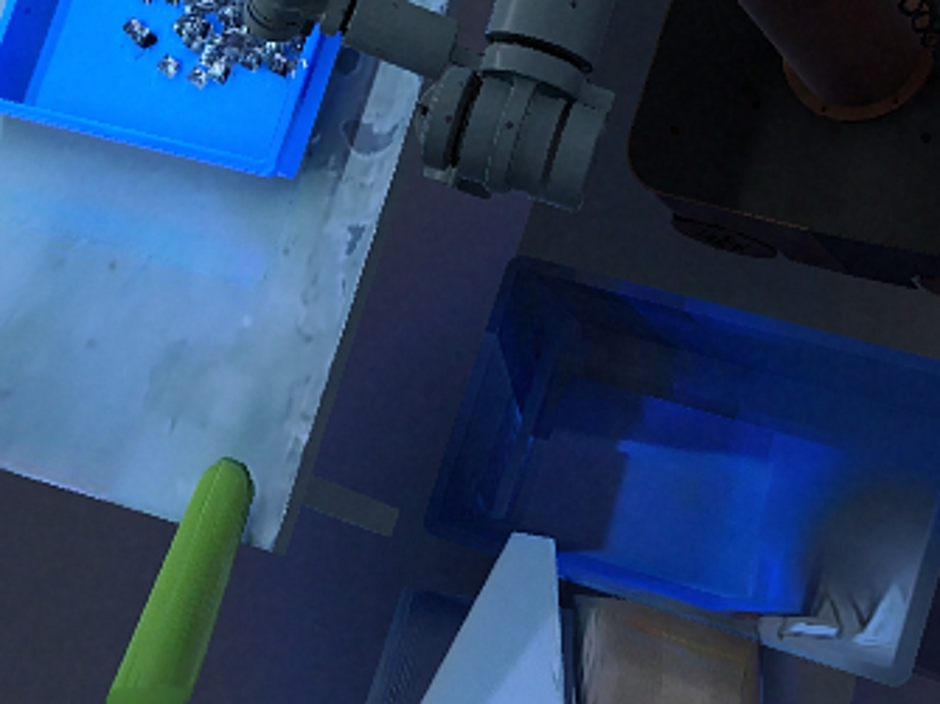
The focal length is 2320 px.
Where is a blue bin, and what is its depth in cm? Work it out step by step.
Position in the image: (851, 517)
Edges: (662, 610), (755, 314)
Apparent span = √((755 - 662)² + (610 - 314)²) = 310 px
Actual span ≈ 34.6 cm
Distance from the camera = focal length × actual span / apparent span = 2320 × 34.6 / 310 = 258.9 cm
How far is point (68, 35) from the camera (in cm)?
283.6
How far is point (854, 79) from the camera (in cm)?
274.3
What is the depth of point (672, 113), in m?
2.94
